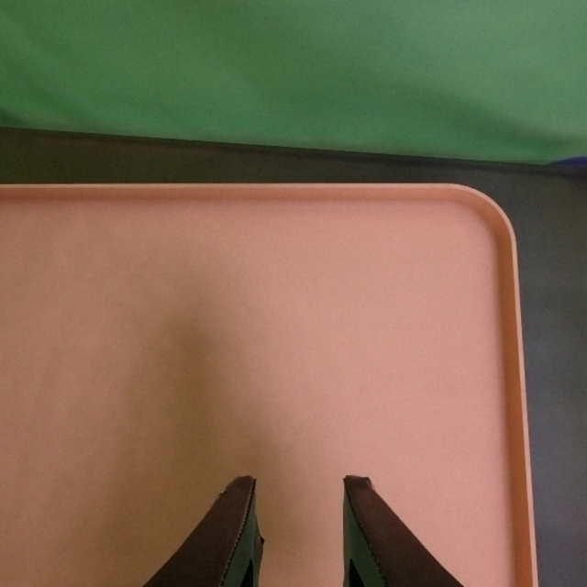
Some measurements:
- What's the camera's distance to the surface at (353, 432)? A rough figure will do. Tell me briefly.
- The surface at (353, 432) has a depth from the camera of 8 in.
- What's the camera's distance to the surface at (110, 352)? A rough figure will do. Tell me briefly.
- The surface at (110, 352) has a depth from the camera of 8 in.
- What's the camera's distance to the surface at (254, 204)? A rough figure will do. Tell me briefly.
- The surface at (254, 204) has a depth from the camera of 9 in.
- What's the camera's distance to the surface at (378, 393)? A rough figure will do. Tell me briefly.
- The surface at (378, 393) has a depth from the camera of 8 in.
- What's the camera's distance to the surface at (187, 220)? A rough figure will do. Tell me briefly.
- The surface at (187, 220) has a depth from the camera of 9 in.
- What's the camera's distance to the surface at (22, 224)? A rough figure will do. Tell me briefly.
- The surface at (22, 224) has a depth from the camera of 9 in.
